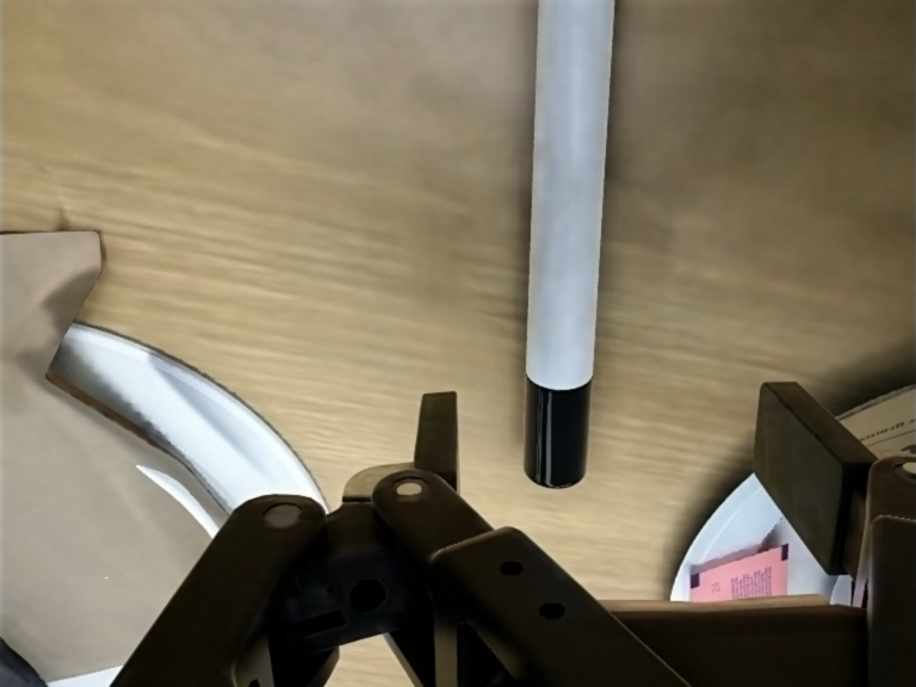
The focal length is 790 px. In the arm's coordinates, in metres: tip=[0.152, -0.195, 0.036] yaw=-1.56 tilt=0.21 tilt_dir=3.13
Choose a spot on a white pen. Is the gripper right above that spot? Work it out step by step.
White pen: pixel (564, 106)
Going straight down, the gripper lands at: (578, 331)
Offset right in the picture ≈ -0.005 m
Offset up in the picture ≈ 0.057 m
Picture right, in the arm's axes = (cos(yaw), sin(yaw)) = (cos(-1.56), sin(-1.56)) = (0.011, -1.000)
Picture up, in the arm's axes = (-sin(yaw), cos(yaw)) = (1.000, 0.011)
Move = offset right × picture right + offset up × picture up = -0.005 × (0.011, -1.000) + 0.057 × (1.000, 0.011) = (0.057, 0.006) m
Goal = tip + move = (0.152, -0.195) + (0.057, 0.006) = (0.209, -0.189) m
Length of the move = √(0.057² + 0.006²) = 0.057 m
Lined up (within 0.02 m)? 0.057 ≥ 0.02, so no
